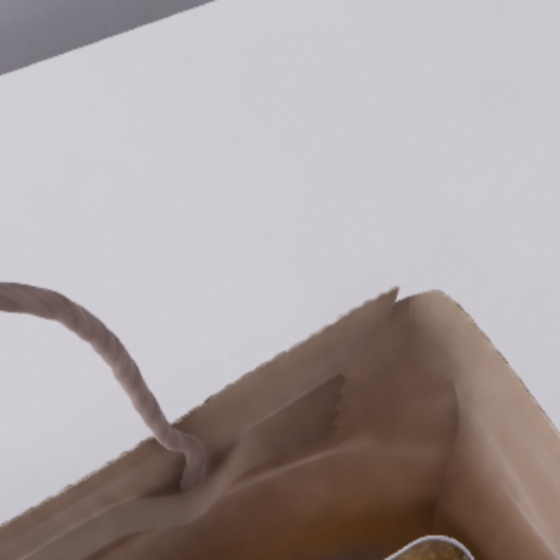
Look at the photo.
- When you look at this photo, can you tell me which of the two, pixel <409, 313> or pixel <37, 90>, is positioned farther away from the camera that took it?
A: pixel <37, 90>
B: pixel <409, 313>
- A
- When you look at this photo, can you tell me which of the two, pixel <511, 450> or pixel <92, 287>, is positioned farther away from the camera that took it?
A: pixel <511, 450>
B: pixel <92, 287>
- B
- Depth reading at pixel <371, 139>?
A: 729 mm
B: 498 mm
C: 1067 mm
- B
